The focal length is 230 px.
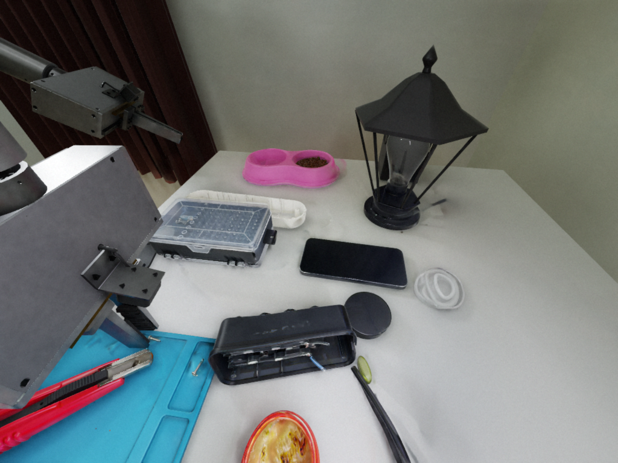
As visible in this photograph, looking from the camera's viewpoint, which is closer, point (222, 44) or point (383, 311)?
point (383, 311)

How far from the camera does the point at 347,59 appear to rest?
2.426 ft

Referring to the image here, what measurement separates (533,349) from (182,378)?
1.223ft

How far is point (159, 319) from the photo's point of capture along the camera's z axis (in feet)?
0.911

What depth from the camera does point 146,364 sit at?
0.231 meters

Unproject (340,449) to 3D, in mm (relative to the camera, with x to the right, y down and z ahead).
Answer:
(26, 182, 194)

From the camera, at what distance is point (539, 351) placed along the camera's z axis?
25.3 centimetres

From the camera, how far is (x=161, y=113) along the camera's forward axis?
83.4 cm

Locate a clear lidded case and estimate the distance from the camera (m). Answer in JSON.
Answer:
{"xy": [198, 234], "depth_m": 0.307}

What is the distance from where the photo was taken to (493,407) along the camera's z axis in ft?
0.708

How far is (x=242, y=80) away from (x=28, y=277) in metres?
0.896

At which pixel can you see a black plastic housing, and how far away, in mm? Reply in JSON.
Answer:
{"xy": [262, 334], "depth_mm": 209}

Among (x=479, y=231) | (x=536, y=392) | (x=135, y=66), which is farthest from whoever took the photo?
(x=135, y=66)

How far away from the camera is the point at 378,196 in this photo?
38.6cm

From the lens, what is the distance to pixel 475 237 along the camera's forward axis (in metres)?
0.386

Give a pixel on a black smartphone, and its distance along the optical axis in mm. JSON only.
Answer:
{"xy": [355, 264], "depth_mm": 331}

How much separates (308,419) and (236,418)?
0.210 ft

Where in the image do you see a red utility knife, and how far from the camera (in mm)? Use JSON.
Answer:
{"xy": [21, 427], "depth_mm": 183}

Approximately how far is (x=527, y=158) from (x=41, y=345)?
919 mm

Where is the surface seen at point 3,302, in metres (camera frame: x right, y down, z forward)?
(-0.157, 0.037, 0.119)

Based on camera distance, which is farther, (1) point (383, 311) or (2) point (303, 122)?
(2) point (303, 122)

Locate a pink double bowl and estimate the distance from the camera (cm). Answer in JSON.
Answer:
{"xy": [270, 163], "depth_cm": 57.4}
